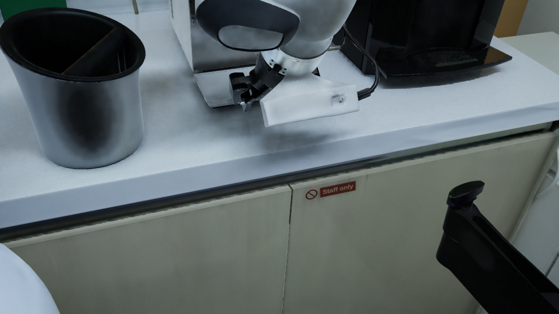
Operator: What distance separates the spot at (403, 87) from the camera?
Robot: 91.9 centimeters
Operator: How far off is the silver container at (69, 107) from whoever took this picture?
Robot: 62.1 centimeters
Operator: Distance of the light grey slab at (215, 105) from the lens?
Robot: 81.0 centimeters
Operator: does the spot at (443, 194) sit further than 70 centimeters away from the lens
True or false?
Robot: true
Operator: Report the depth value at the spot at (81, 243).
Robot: 73.4 centimeters
